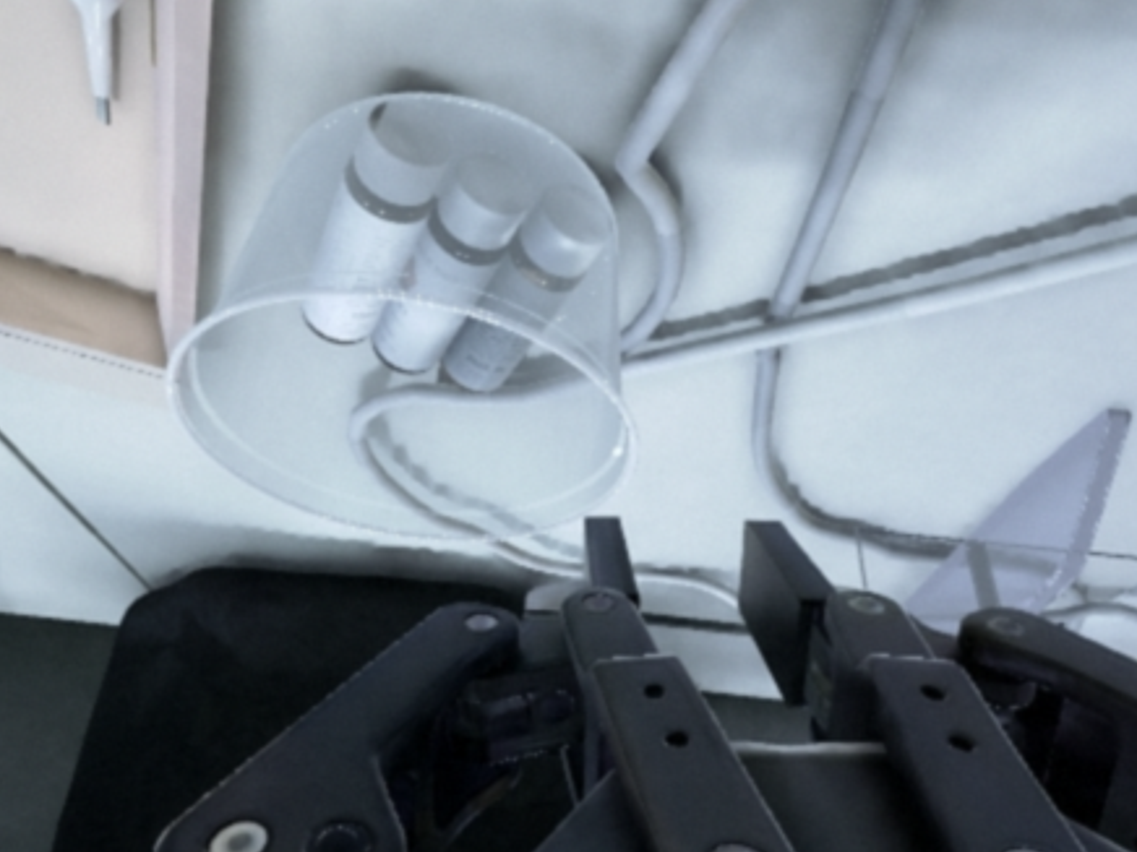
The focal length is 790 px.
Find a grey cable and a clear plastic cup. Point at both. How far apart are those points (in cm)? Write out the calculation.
Grey cable: pixel (882, 63), depth ≈ 16.9 cm
Clear plastic cup: pixel (246, 389), depth ≈ 22.2 cm
Offset across the image ≈ 16.9 cm
Depth offset = 22.2 - 16.9 = 5.3 cm
Distance = sqrt(offset across the image^2 + depth offset^2) = sqrt(16.9^2 + 5.3^2) = 17.7 cm
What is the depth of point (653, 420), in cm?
31.2
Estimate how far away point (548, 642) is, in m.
0.122
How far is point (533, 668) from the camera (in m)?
0.116
